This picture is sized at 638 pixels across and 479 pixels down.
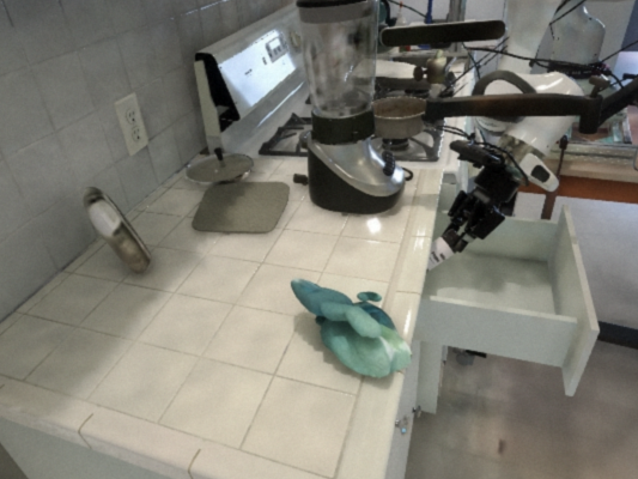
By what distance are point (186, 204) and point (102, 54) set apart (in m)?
0.332

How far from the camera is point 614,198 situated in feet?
3.855

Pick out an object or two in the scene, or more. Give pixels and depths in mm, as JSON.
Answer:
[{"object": "blender", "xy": [381, 179], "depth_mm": 854}, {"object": "grey pot holder", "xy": [261, 206], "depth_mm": 936}, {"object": "striped oven mitt", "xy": [113, 222], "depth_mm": 713}]

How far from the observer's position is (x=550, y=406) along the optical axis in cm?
157.9

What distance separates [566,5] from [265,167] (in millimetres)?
859

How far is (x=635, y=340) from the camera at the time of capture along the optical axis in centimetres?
165.8

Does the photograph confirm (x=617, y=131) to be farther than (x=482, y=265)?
Yes

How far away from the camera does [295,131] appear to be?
1397 millimetres

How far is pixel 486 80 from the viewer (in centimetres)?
86.5

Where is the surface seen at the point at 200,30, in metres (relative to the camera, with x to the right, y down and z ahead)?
(-0.305, -0.534, 1.150)

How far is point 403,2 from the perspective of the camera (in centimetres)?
225.3

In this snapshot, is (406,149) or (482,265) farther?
(406,149)

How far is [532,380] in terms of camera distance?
1.669 m

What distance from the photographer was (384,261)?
0.775 m

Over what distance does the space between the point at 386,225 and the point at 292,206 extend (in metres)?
0.201

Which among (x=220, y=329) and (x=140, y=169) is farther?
(x=140, y=169)

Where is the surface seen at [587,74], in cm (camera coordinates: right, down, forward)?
(69.6, -43.0, 125.9)

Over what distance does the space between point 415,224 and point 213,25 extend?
792 mm
